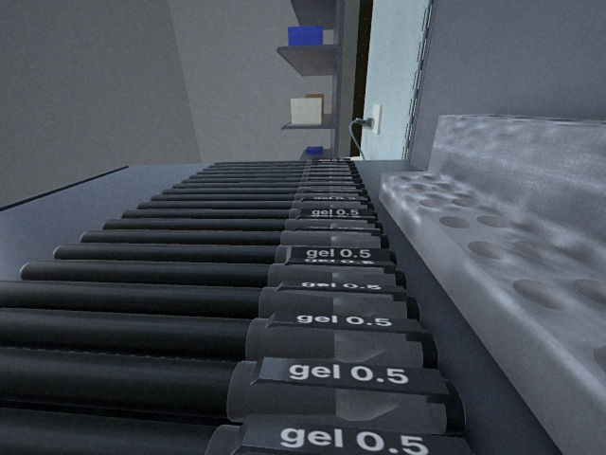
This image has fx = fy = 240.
Q1. Range to pixel x=139, y=386 in cm?
A1. Maybe 5.2 cm.

Q2. From the camera, how far is pixel x=222, y=293 in cm?
A2. Roughly 7.6 cm from the viewpoint.

Q3. Between pixel x=579, y=199 and pixel x=63, y=340, what's the distance in cm?
A3. The distance is about 15.2 cm.

Q4. Is pixel x=63, y=340 more in the foreground than pixel x=5, y=209?
A4. yes

Q5. What is the Euclidean distance between pixel x=222, y=293 and pixel x=139, y=386 in cm?
A5. About 2.9 cm apart.

Q6. As seen in the photo, which lies farther from the camera: pixel x=530, y=100 or pixel x=579, y=199?
A6. Pixel x=530, y=100.

Q7. Find the distance between pixel x=530, y=100 and pixel x=415, y=240. (Unit: cm)
A7. My estimate is 9.4 cm.

